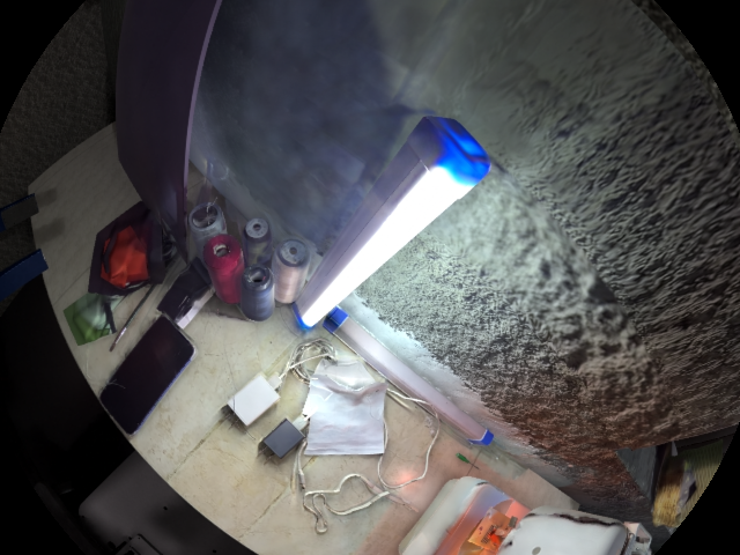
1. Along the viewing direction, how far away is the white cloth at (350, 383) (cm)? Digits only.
35.0
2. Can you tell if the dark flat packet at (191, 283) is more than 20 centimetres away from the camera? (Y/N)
Y
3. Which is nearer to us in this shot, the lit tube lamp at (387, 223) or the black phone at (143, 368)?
lit tube lamp
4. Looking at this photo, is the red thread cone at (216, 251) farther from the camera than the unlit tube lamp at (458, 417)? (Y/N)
N
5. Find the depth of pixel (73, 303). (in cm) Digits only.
24.3
